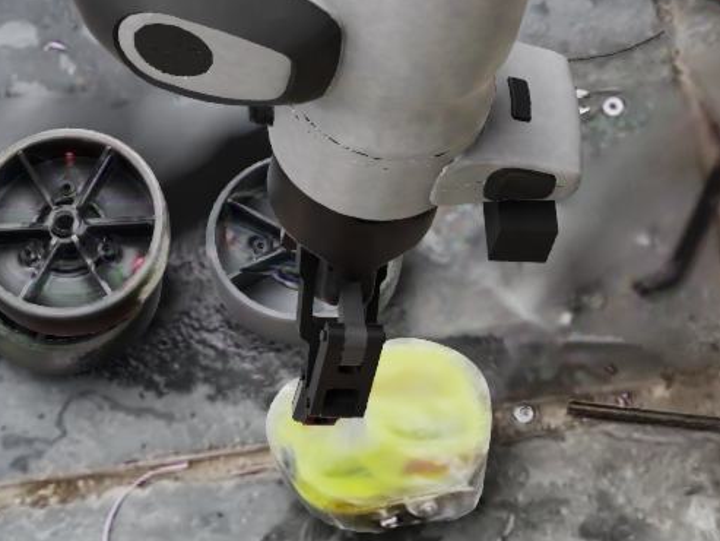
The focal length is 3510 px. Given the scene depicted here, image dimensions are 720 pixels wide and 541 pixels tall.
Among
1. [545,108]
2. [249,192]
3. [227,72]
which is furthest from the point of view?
[249,192]

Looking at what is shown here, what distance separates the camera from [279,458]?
1847mm

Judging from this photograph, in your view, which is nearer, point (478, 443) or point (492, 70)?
point (492, 70)

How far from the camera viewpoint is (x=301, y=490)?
6.069ft

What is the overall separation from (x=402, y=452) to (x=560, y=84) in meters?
0.396

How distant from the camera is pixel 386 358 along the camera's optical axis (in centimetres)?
185.9

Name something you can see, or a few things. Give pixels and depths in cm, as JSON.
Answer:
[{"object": "black wheel", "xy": [81, 202], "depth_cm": 189.6}]

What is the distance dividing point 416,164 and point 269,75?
0.088 m

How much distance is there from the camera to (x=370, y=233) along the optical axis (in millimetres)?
1480

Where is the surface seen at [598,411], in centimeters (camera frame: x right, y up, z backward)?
(12.8, -7.6, -188.8)

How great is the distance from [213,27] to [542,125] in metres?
0.182

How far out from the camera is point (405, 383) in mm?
1852

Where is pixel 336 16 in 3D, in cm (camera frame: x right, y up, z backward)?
(-0.9, 9.8, -135.5)

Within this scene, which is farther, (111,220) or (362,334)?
(111,220)

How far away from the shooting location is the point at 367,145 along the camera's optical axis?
141.6 centimetres

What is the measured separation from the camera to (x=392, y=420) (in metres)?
1.842

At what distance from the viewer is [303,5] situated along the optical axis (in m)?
1.349

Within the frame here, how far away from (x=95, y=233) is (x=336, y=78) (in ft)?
1.750
